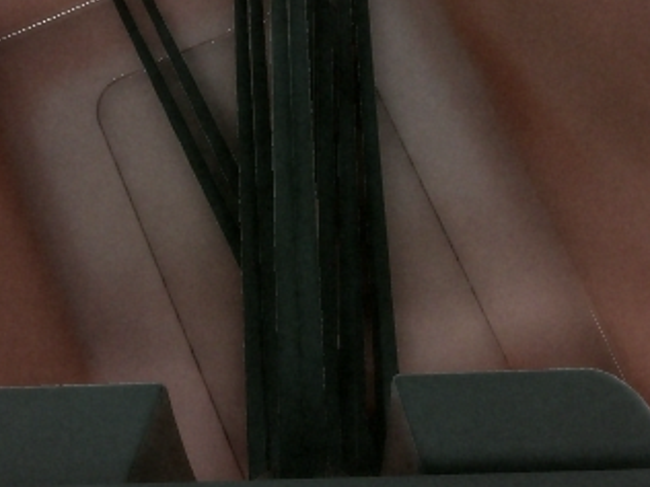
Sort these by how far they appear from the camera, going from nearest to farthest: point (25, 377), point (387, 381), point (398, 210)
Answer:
point (25, 377) → point (387, 381) → point (398, 210)

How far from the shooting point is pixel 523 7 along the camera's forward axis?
0.174m

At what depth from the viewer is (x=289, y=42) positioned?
0.551 ft

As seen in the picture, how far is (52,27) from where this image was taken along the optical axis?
0.204 meters

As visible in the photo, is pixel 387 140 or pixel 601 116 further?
pixel 387 140

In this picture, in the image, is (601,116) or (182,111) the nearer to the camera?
(601,116)

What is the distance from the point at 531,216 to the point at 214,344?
11.8 centimetres

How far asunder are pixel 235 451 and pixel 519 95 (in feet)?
0.492

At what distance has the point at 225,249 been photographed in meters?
0.200

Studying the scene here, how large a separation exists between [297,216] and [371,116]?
0.057m

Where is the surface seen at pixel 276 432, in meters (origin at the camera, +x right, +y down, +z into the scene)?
(-0.015, 0.059, 0.183)

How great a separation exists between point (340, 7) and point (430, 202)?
7.6 cm

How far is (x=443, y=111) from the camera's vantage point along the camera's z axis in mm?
207

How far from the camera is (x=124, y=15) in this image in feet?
0.659

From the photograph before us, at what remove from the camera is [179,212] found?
201 millimetres

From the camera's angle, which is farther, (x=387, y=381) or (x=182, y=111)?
(x=182, y=111)

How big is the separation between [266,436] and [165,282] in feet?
0.203

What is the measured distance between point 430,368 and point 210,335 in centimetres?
7.5

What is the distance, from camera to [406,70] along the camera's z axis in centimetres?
20.7

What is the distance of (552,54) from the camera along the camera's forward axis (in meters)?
0.172

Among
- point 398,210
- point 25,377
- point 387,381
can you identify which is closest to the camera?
point 25,377

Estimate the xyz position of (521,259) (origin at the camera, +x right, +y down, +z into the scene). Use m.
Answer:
(0.067, 0.005, 0.203)

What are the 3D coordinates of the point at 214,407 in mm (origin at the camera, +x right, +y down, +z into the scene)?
(-37, 55, 195)
